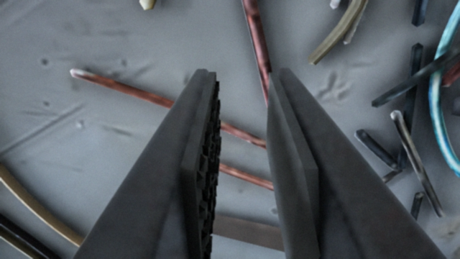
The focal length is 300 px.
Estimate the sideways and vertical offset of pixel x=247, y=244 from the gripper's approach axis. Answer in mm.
6 millimetres to the right / 111 millimetres down
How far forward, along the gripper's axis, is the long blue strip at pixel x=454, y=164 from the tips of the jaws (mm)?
40 millimetres
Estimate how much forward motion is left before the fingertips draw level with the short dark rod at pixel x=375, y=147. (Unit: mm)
45 millimetres
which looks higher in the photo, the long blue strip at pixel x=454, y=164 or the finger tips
The finger tips
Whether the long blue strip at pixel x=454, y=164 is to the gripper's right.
Yes
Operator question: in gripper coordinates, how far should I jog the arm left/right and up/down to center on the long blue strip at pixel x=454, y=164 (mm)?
105 millimetres to the right / 45 millimetres down
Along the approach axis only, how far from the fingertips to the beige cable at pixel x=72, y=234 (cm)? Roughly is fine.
5 centimetres
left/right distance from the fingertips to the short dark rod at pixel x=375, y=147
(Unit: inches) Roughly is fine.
3 inches to the right
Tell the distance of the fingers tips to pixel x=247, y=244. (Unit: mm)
122 millimetres
